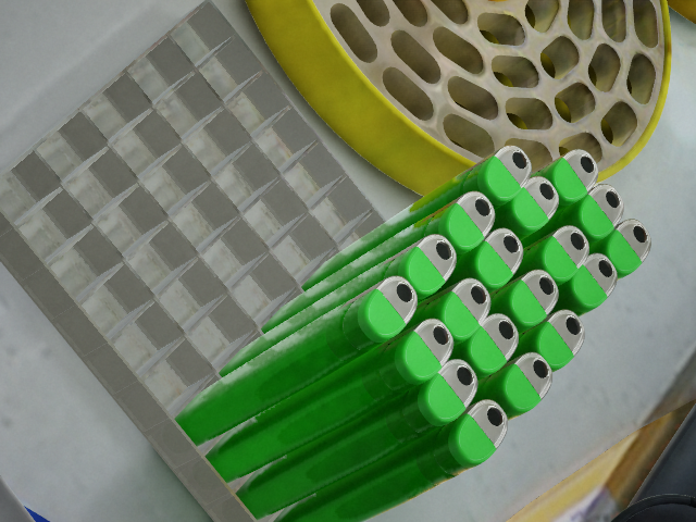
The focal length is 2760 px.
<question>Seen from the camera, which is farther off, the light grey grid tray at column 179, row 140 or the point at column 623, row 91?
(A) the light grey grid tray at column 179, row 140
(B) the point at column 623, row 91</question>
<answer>B</answer>
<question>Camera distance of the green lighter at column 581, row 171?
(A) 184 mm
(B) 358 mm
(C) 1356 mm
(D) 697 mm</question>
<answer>D</answer>
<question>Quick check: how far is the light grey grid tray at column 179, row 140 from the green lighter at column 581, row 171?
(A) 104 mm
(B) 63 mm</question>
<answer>A</answer>
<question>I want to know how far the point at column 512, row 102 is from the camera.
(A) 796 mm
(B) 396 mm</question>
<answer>A</answer>
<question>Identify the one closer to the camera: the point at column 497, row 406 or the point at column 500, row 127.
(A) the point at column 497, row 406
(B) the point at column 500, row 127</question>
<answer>A</answer>
